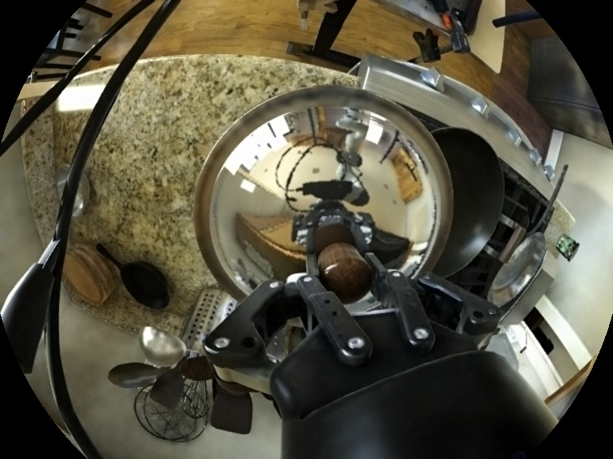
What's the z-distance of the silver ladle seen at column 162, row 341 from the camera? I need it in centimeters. about 24.1 cm
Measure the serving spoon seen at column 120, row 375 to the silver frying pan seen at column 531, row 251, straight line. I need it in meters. about 1.071 m
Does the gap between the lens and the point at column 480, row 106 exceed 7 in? yes
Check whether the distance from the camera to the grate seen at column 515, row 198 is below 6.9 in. no
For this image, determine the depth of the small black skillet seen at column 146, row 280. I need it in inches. about 18.1 in
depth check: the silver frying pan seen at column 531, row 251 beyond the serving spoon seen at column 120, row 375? yes
